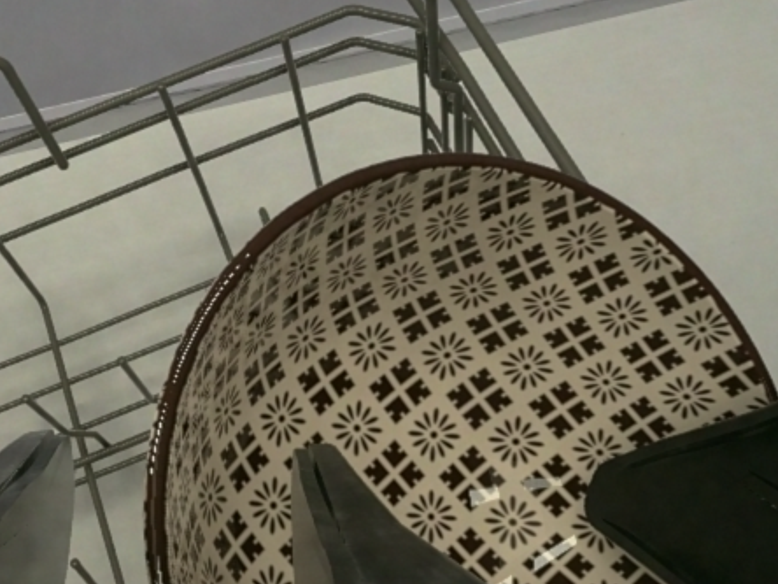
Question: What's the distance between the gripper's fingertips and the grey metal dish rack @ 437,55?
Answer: The grey metal dish rack @ 437,55 sits 0.290 m from the gripper's fingertips.

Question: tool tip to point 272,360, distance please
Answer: Point 272,360 lies roughly 0.051 m from the fingertips.

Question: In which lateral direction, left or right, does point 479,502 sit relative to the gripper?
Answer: To grasp point 479,502, the jaws have to slide right.

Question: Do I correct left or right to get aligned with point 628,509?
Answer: Point 628,509 is positioned to the gripper's right.

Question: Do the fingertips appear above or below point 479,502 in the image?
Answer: In the image, the fingertips are above point 479,502.

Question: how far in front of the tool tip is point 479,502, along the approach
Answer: The gripper's remaining advance to be level with point 479,502 is 0.025 m.

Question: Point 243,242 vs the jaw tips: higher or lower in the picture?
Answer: In the picture, point 243,242 appears higher than the jaw tips.

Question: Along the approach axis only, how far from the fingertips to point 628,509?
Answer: In the pointing direction, the distance still to close between the jaws and point 628,509 is 0.016 m.

